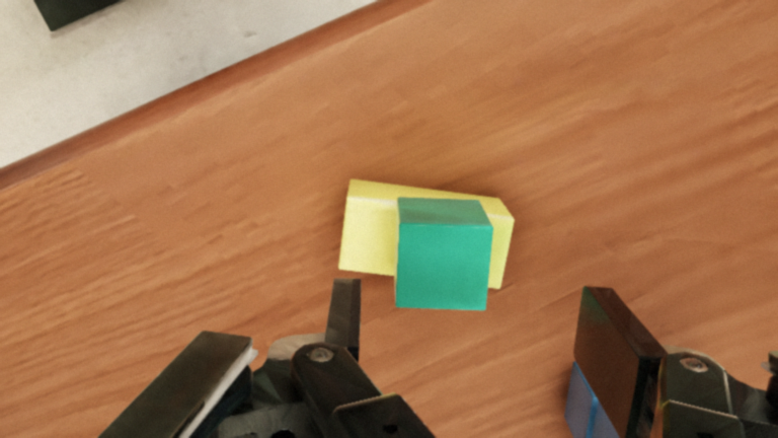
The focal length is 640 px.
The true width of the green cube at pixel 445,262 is 1.2 inches.
